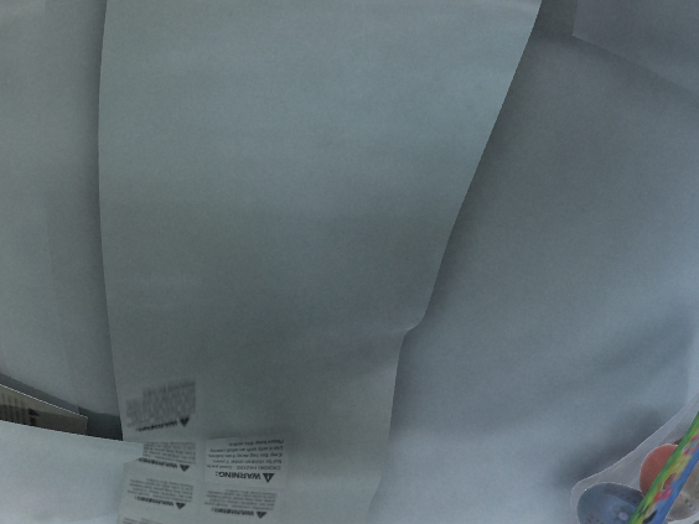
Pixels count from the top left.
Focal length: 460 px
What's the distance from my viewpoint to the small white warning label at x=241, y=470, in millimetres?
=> Approximately 135 mm.
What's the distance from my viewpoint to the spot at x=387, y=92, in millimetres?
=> Approximately 86 mm.
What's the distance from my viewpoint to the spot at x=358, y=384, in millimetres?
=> Approximately 131 mm.
